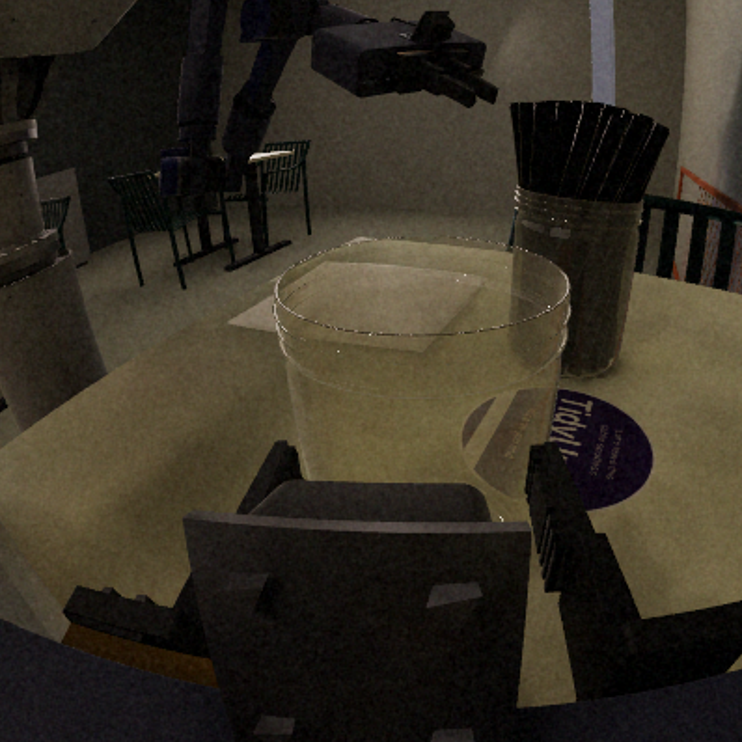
- wrist image vertical delta from the gripper axis to the black straw located at (619, 127): up: 0.097 metres
- forward reach from the fingertips to point (683, 603): 0.010 metres
- lateral and vertical gripper move to point (683, 603): right: 0.118 metres and down: 0.095 metres
- point (714, 532) above/below tool axis (wrist cam): down: 0.094 metres
